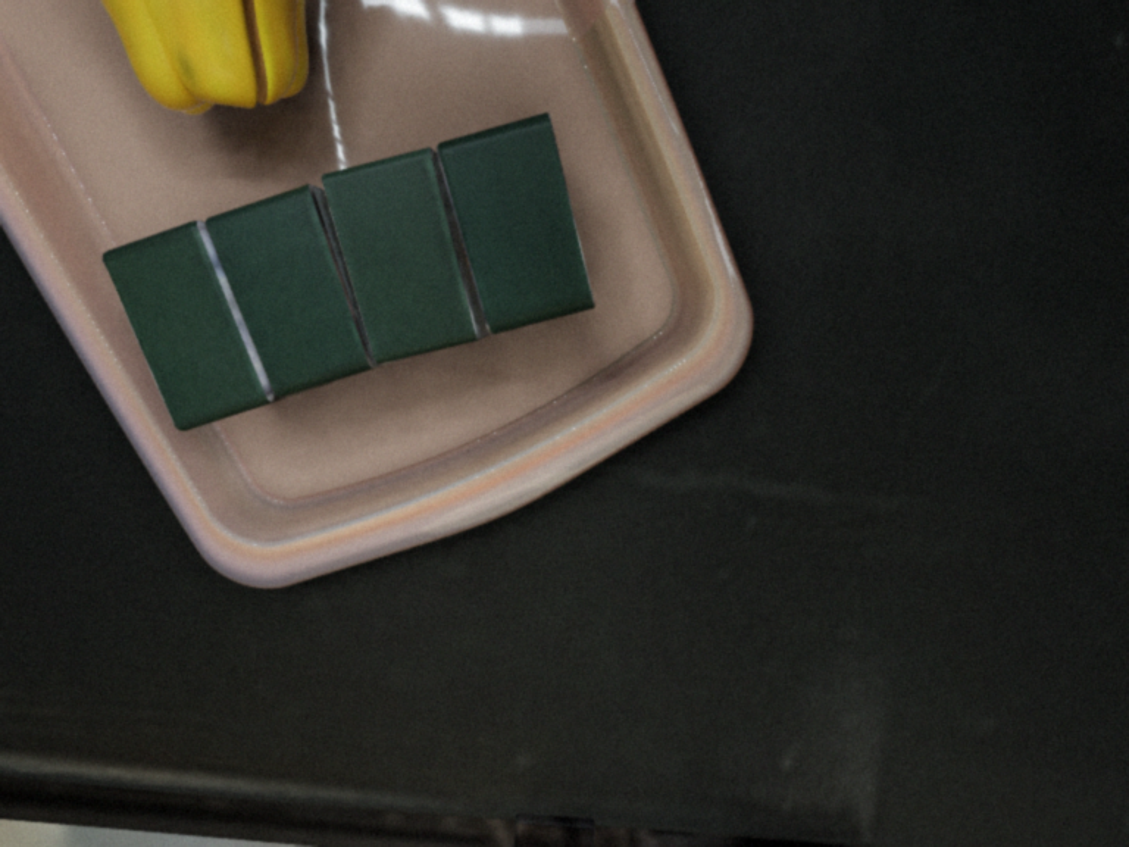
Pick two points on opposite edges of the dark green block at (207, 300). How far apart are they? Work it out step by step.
Actual size: about 3.7 cm
Opposite edges: (175, 226), (254, 408)
Apparent size = sqrt((254 - 175)^2 + (408 - 226)^2) = 198 px
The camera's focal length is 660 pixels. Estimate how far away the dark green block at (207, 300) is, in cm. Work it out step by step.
Distance from the camera = focal length * actual size / apparent size = 660 * 3.7 / 198 = 12.3 cm
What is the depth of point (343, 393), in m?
0.171
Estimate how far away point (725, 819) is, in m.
0.192
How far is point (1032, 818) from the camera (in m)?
0.190
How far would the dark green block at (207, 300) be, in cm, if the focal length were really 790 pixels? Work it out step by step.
Distance from the camera = focal length * actual size / apparent size = 790 * 3.7 / 198 = 14.8 cm
